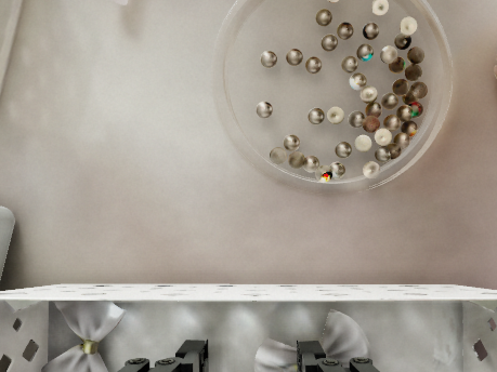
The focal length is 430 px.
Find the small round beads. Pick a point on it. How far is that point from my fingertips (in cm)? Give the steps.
Where the fingertips would meet: at (252, 359), depth ≈ 16.8 cm
Small round beads: at (416, 108), depth ≈ 17.6 cm
Forward = object depth − fingertip depth = 17.6 − 16.8 = 0.8 cm
Right of the fingertips ≈ 6.6 cm
Down from the fingertips ≈ -10.0 cm
Total distance = √(forward² + right² + down²) = √(0.8² + 6.6² + (-10.0)²) = 12.0 cm
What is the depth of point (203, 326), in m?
0.18
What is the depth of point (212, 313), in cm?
17.6
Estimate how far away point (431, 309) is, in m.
0.18
